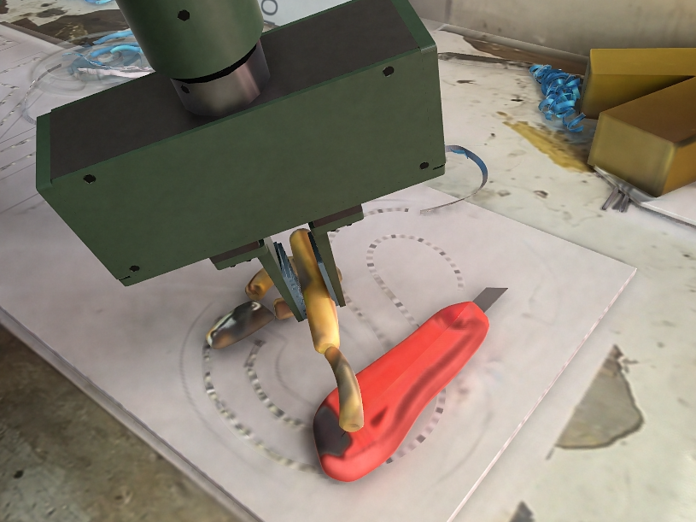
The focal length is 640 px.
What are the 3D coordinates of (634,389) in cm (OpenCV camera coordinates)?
(18.2, 8.1, 41.4)

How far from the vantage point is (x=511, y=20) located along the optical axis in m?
0.851

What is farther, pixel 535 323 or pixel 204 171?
pixel 535 323

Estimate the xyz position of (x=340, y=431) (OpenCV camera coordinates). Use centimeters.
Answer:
(-0.4, 9.6, 36.1)

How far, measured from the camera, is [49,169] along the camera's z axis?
23.0 centimetres

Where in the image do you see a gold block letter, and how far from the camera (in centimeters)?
[667,98], 60.0 centimeters

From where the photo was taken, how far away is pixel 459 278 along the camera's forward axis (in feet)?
1.593

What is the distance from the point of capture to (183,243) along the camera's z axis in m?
0.271

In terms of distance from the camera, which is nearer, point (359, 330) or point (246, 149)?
point (246, 149)

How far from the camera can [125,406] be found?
395mm

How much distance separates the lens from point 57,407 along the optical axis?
40.3 cm

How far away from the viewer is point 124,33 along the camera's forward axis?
2.723 feet

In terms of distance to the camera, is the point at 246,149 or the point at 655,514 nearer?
the point at 246,149

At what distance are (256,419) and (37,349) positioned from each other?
17.6 centimetres

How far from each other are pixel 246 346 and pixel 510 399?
17.5 centimetres

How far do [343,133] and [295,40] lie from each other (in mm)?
40

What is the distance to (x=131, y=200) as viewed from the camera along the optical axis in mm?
243

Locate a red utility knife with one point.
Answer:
(434, 349)

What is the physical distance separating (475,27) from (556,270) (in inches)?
20.21

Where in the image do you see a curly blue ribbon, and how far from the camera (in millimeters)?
(568, 82), 701 millimeters
